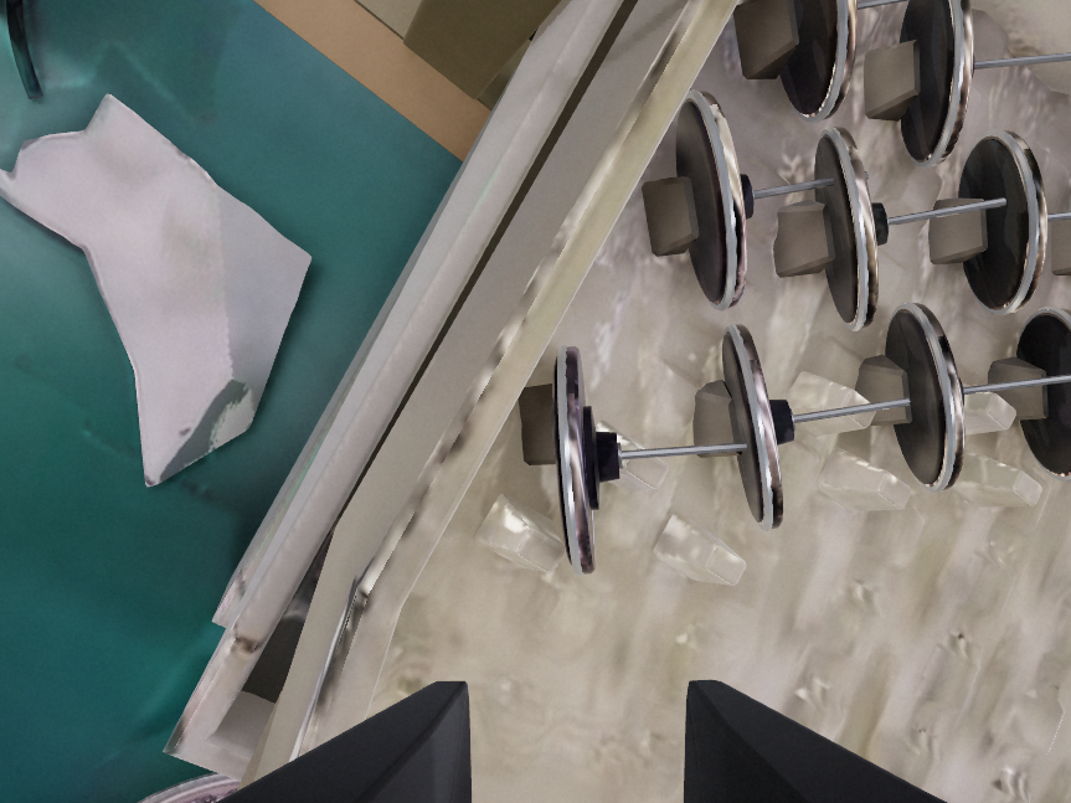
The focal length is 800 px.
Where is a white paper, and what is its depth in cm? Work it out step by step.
Location: (195, 282)
Opposite edges: (95, 113), (253, 418)
Span in the image = √((253 - 95)² + (418 - 113)²) = 343 px
True span ≈ 11.2 cm
Distance = focal length · true span / span in the image = 800 · 11.2 / 343 = 26.1 cm
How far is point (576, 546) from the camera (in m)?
0.123
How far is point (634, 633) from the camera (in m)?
0.159
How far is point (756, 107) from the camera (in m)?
0.166
